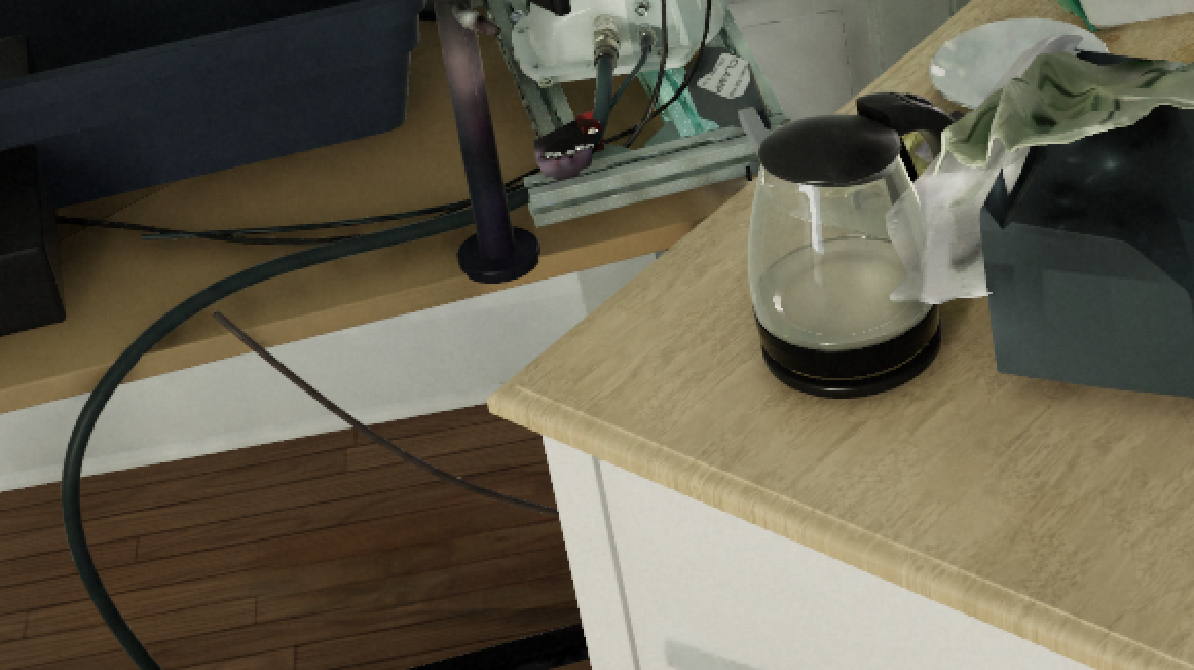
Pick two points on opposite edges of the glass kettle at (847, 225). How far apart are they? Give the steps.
Physical size ~ 23.2 cm
Endpoints: (835, 380), (858, 96)
Size in the image = sqrt((858 - 835)**2 + (380 - 96)**2) = 285 px
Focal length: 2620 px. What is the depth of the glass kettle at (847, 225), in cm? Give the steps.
Depth = focal length * physical size / size in the image = 2620 * 23.2 / 285 = 213.3 cm
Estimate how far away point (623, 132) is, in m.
2.630
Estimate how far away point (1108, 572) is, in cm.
194.8
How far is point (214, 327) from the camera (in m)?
2.462
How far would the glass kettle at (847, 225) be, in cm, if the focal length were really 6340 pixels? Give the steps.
Depth = focal length * physical size / size in the image = 6340 * 23.2 / 285 = 516.1 cm
